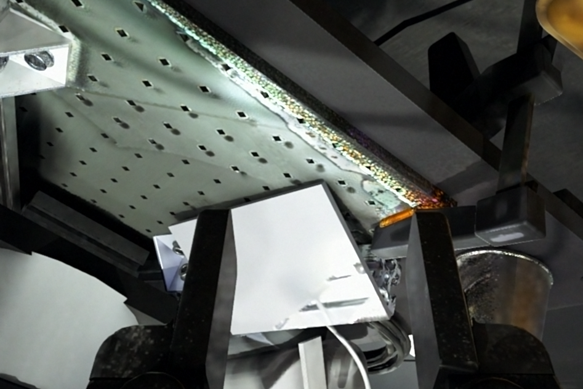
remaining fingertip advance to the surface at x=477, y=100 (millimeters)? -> 208 mm.
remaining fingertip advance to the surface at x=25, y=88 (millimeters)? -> 190 mm.
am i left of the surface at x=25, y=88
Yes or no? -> No.
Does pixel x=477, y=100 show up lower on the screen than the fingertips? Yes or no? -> No.
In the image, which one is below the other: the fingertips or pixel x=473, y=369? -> Pixel x=473, y=369.
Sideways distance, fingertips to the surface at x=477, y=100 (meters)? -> 0.100 m right.
